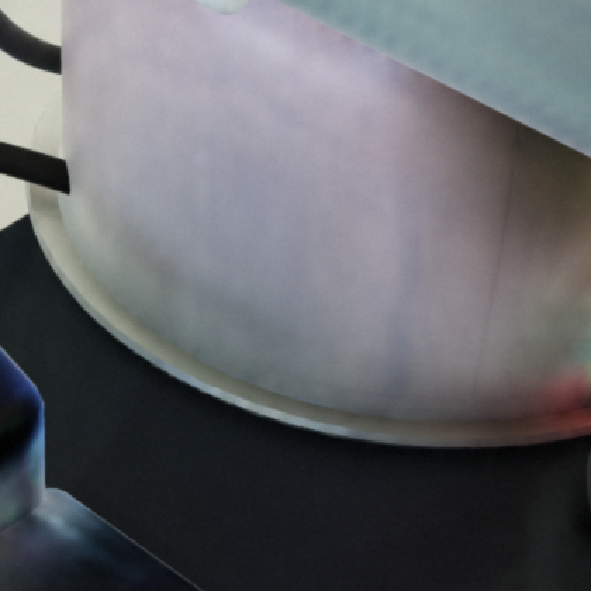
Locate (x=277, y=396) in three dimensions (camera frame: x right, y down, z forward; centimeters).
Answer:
(-0.2, 1.3, 22.9)

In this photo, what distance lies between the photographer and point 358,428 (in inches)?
8.82

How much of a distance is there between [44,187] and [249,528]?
7.1 centimetres

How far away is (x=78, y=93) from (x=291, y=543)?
0.223 feet

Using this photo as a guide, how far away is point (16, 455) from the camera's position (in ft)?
0.650

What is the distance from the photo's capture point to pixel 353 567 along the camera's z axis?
21.0 cm

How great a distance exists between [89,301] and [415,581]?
62 mm

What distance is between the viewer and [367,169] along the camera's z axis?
0.204m

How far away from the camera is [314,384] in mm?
227

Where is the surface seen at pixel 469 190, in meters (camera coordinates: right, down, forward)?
(0.021, -0.012, 0.204)

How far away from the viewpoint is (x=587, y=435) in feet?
0.747

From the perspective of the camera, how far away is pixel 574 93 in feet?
0.443

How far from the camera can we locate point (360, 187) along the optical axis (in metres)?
0.205

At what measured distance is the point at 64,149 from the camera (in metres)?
0.252

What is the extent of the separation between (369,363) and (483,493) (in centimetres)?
2.2

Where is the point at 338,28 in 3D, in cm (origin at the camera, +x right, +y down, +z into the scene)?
(0.4, -2.4, 15.6)
